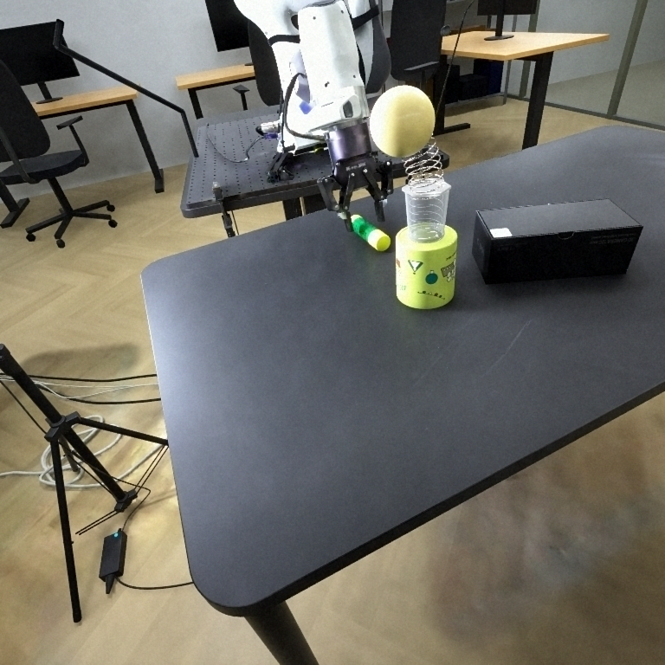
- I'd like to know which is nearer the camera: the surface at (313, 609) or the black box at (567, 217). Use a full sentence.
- The nearer to the camera, of the surface at (313, 609) and the black box at (567, 217), is the black box at (567, 217).
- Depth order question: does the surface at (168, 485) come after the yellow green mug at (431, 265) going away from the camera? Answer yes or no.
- Yes
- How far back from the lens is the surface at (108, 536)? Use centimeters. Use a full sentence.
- The distance from the camera to the surface at (108, 536) is 113.8 cm.
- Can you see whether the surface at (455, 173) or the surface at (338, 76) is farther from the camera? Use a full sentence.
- Of the surface at (455, 173) and the surface at (338, 76), the one with the larger depth is the surface at (455, 173).
